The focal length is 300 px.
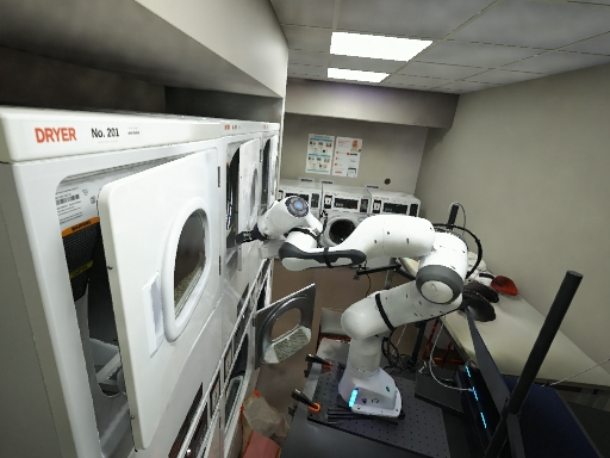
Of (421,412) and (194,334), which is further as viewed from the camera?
(421,412)

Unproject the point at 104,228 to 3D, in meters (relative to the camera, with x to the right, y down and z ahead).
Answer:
(-0.248, -0.001, 0.375)

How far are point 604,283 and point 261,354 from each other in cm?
205.6

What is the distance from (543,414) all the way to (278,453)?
1244 mm

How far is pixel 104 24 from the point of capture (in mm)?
621

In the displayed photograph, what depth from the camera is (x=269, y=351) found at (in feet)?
6.75

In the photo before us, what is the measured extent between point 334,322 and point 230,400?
3.187ft

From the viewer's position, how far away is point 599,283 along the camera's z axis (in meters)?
1.72

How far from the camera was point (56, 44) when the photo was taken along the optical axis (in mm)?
922

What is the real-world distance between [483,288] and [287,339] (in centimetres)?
147.1

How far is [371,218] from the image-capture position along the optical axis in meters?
0.80

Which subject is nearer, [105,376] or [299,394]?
[105,376]

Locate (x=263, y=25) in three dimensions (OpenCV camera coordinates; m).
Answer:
(-0.179, -0.883, 1.322)

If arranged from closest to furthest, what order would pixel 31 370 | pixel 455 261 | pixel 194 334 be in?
pixel 31 370 < pixel 455 261 < pixel 194 334

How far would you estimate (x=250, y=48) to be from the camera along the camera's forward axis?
1.15m

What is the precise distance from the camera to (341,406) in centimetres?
104.3

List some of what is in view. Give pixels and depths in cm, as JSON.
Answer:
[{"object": "dryer door", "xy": [178, 270], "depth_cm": 63.4}]

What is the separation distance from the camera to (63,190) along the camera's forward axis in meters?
0.39
